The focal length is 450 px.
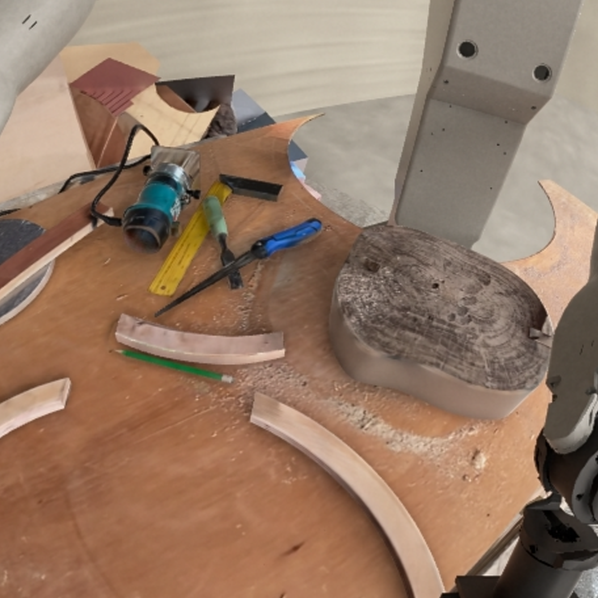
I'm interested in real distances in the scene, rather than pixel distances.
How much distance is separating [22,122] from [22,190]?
21.5cm

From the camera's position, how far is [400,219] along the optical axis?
850 millimetres

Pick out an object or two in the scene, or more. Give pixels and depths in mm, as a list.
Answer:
- tree stump slab (437, 329): 528 mm
- teal trim router (164, 205): 638 mm
- blue handled hand saw (312, 227): 693 mm
- black power cord (108, 220): 631 mm
- reddish-brown wood strip (78, 228): 628 mm
- curved light wood segment (224, 354): 524 mm

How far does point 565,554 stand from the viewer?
0.698 ft

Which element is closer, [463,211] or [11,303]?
[11,303]

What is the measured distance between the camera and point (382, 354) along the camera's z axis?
495mm

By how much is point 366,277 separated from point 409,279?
60mm

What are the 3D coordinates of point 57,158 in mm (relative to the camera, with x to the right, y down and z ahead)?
(-749, -444, 1206)

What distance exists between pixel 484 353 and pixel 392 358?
12.0cm

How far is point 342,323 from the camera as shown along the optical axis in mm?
525

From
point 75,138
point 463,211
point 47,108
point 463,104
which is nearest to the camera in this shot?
point 463,104

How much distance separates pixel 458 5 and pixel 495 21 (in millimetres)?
56

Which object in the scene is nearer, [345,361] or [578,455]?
[578,455]

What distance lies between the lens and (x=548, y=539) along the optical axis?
233mm

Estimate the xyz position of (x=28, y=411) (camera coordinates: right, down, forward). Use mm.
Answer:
(-307, 128, 434)

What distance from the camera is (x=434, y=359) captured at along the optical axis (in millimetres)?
496

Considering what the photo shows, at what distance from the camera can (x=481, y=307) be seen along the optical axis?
0.56 meters

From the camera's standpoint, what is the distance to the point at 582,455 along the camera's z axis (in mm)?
213
